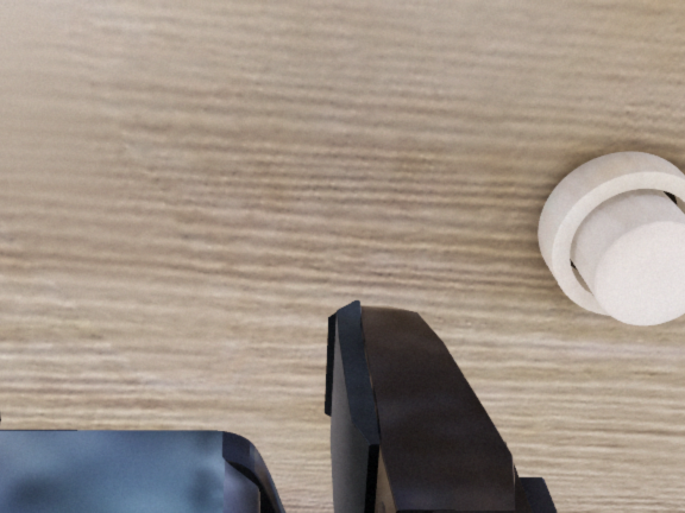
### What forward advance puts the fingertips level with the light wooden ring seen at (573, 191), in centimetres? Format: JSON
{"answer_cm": 10.3}

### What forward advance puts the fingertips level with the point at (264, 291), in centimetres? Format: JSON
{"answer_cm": 11.2}

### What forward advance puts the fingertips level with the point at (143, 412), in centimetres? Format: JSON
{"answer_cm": 11.1}

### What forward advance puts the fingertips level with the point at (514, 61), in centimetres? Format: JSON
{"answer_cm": 11.3}

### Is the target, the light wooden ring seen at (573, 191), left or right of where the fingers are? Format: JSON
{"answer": "right"}

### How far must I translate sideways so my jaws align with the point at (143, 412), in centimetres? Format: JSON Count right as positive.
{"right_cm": -1.9}

